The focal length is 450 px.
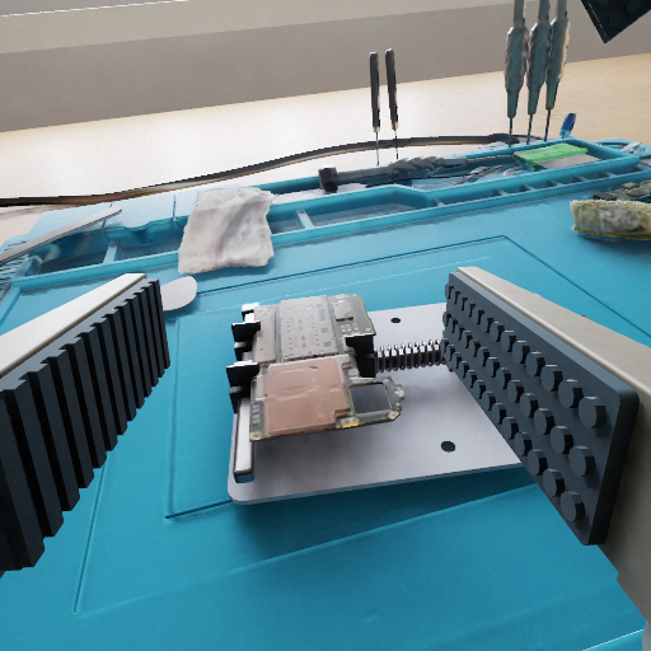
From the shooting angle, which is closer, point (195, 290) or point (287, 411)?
point (287, 411)

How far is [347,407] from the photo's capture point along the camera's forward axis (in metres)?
0.118

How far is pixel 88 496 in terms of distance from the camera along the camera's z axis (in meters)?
0.127

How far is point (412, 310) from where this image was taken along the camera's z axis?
0.597 feet

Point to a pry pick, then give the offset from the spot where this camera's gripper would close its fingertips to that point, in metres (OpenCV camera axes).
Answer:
(185, 293), offset (-0.061, -0.012, 0.111)

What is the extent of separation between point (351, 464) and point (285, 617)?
3.9 centimetres

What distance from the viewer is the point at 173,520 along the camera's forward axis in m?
0.120

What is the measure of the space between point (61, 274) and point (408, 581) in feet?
0.729

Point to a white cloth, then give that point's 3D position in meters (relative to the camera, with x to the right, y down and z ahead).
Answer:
[242, 232], at (-0.046, -0.052, 0.250)

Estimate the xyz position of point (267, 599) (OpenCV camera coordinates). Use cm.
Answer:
(-1.3, 6.1, 10.1)

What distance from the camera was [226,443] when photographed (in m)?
0.139

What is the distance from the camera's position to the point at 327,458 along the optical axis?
0.411 ft

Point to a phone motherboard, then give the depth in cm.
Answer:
(301, 403), 12.0 cm

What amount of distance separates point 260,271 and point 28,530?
190mm

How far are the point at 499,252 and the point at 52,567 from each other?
218 mm

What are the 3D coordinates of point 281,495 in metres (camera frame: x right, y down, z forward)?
(-0.011, 0.044, 0.117)

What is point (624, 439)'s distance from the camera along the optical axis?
0.147 feet

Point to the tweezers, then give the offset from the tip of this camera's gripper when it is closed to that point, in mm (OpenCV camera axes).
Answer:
[98,216], offset (-127, -60, 161)

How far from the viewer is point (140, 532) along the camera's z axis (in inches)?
4.64

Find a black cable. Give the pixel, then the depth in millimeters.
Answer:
(195, 183), 338 millimeters

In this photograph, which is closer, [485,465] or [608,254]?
[485,465]

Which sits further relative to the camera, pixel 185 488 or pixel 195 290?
pixel 195 290
